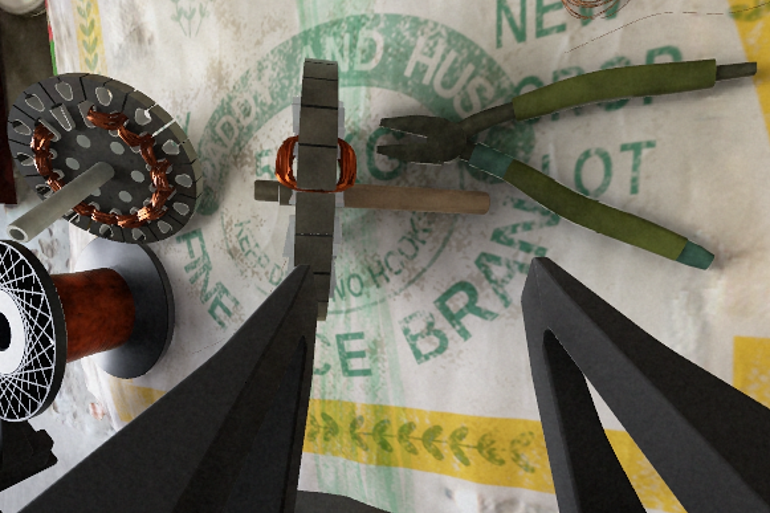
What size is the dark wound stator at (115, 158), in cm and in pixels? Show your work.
Actual size ~ 12.9 cm
Edges: (13, 157), (198, 159)
Size in the image = sqrt((198 - 13)**2 + (159 - 157)**2) = 185 px
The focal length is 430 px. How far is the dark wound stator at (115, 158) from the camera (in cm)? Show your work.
Distance = focal length * actual size / size in the image = 430 * 12.9 / 185 = 30.0 cm
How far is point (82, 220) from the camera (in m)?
0.322
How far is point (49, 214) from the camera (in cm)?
24.5
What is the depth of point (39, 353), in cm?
27.3
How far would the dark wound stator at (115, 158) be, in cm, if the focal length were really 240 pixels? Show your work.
Distance = focal length * actual size / size in the image = 240 * 12.9 / 185 = 16.7 cm
